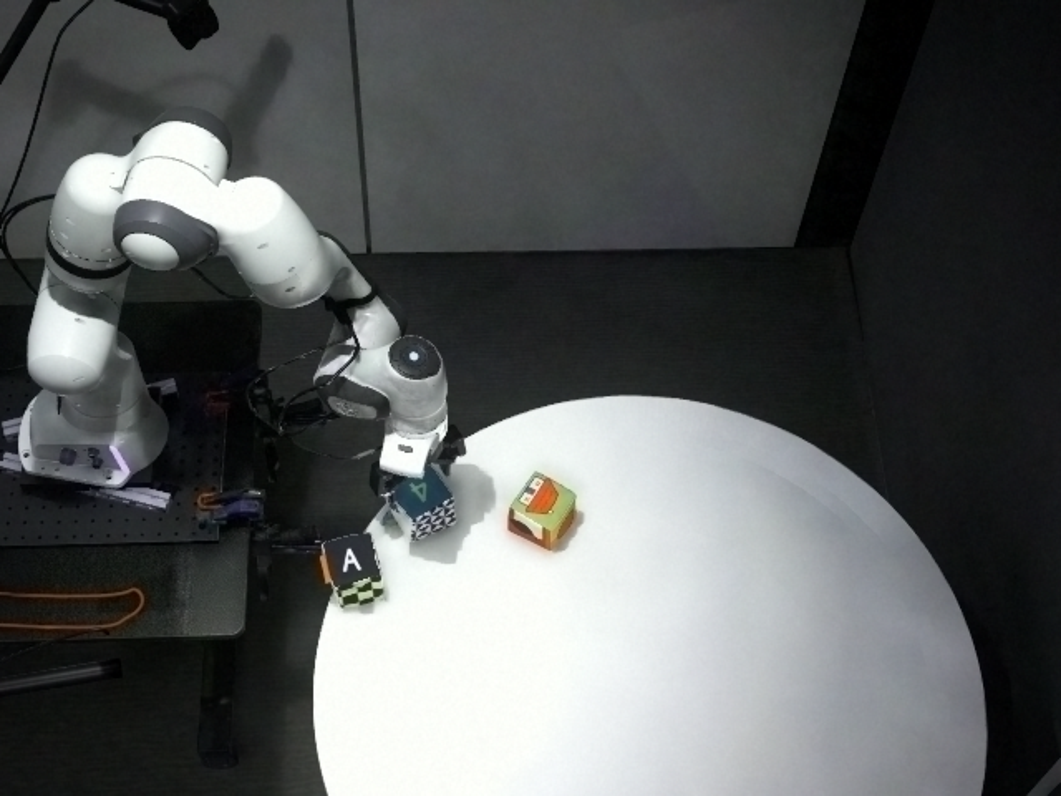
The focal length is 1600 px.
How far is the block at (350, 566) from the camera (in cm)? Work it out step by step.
Real size ≈ 10.6 cm
Edge pixels: (343, 537), (360, 604)
Apparent size = √((360 - 343)² + (604 - 537)²) = 69 px
Distance = focal length × real size / apparent size = 1600 × 10.6 / 69 = 245.8 cm
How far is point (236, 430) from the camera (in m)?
2.527
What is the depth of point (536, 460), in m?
2.571
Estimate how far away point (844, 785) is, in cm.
231.2
